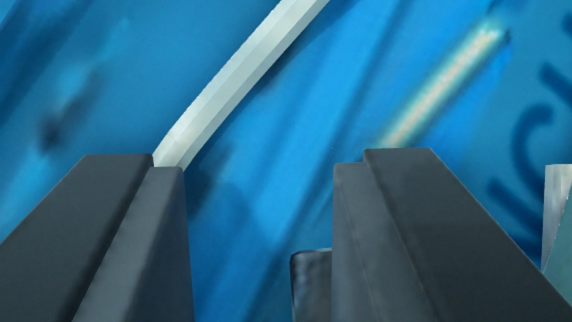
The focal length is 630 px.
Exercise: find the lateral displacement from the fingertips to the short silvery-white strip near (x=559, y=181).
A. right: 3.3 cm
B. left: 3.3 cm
A
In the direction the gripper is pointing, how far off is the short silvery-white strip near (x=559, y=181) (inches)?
0.3 in.
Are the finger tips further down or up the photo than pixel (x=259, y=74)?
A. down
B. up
A
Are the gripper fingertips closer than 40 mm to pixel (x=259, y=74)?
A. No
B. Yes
B
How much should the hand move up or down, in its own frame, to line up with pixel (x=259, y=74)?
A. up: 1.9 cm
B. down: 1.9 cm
A
